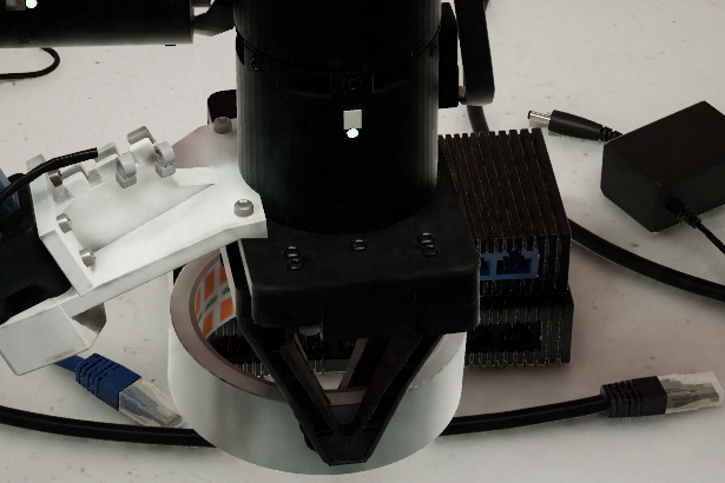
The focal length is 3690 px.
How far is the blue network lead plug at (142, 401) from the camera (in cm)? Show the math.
Real size ~ 4.4 cm
Edges: (79, 363), (181, 424)
Apparent size = sqrt((181 - 79)**2 + (424 - 363)**2) = 119 px
Depth = focal length * real size / apparent size = 3690 * 4.4 / 119 = 136.4 cm
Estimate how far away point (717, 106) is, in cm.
145.0
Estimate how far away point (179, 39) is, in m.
1.002
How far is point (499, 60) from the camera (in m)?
1.474
